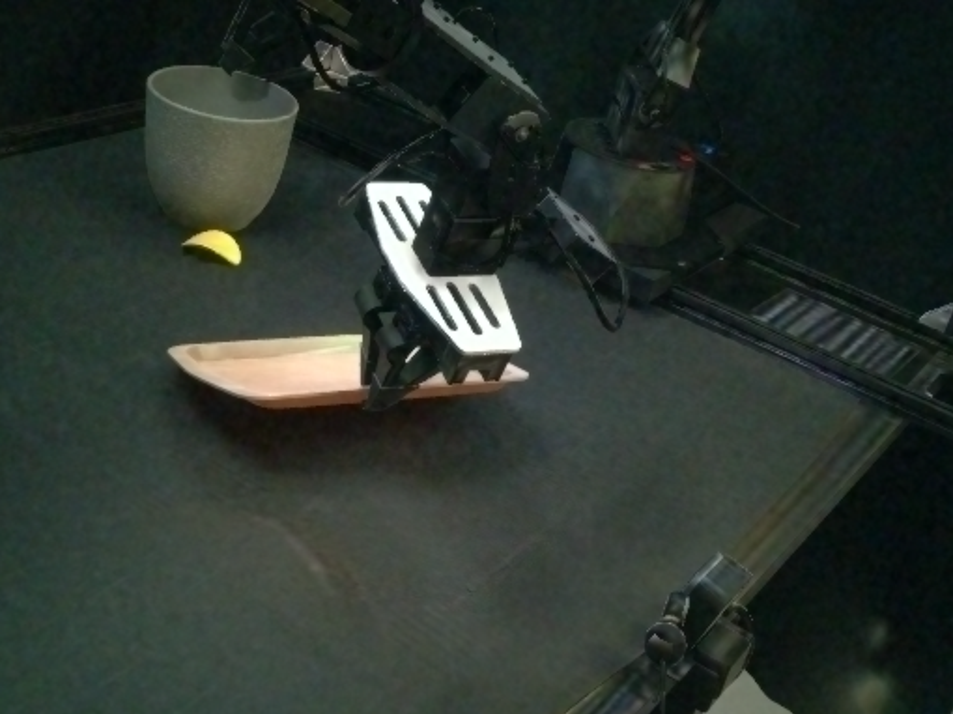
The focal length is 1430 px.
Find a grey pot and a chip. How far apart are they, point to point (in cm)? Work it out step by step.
Grey pot: pixel (238, 157), depth ≈ 115.6 cm
Chip: pixel (227, 245), depth ≈ 117.4 cm
Offset across the image ≈ 7.0 cm
Depth offset = 117.4 − 115.6 = 1.8 cm
Total distance = √(offset across the image² + depth offset²) = √(7.0² + 1.8²) = 7.2 cm
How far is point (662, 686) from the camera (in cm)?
79.5
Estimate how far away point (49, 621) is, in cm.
75.2
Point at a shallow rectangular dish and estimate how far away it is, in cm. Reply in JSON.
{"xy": [286, 385], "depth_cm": 94.7}
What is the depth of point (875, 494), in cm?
149.1
